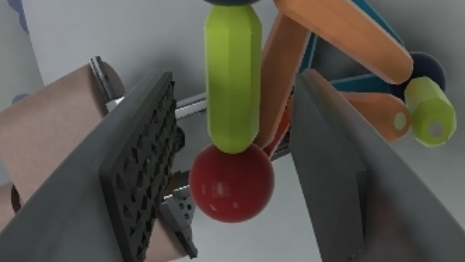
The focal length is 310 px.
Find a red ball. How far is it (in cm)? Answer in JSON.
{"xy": [224, 195], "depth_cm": 10.1}
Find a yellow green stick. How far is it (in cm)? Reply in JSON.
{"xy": [439, 112], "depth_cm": 8.4}
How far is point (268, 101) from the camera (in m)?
0.120
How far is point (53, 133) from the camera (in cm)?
16.9
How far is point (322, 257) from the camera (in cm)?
5.2
